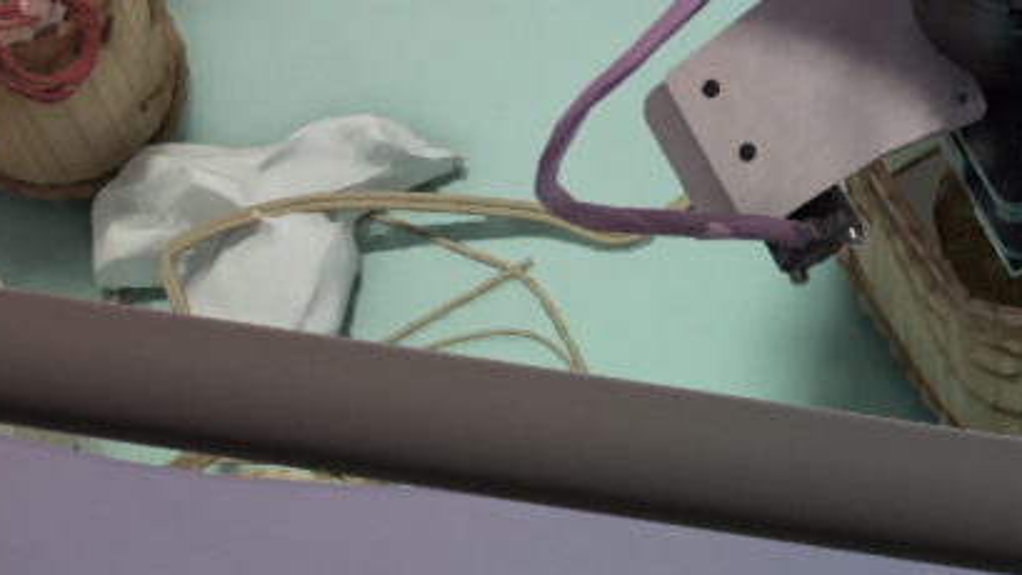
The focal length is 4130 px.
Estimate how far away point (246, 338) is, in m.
0.535
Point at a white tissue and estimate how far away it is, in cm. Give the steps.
Pixel: (141, 228)
Edges: (92, 240), (397, 120)
Apparent span = √((397 − 92)² + (240 − 120)²) = 328 px
Real span ≈ 9.7 cm
Distance = focal length × real span / apparent span = 4130 × 9.7 / 328 = 122.1 cm
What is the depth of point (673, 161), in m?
1.061
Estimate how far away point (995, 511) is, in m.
0.526
